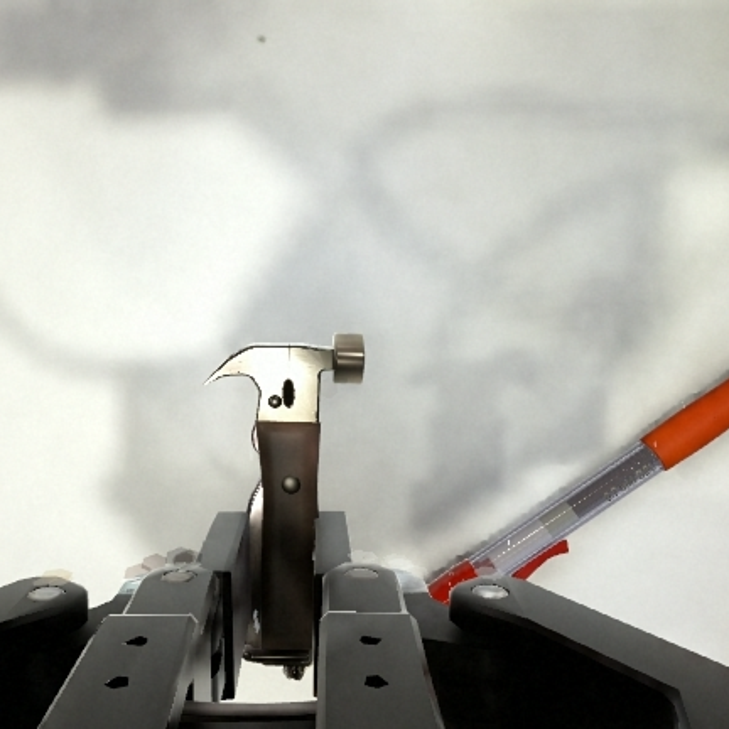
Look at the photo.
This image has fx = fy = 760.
Counting only the direction the gripper points, the pen is ahead of the jaw tips by 1.9 inches.
You point straight at the pen after moving 4.7 inches right and 0.9 inches up.
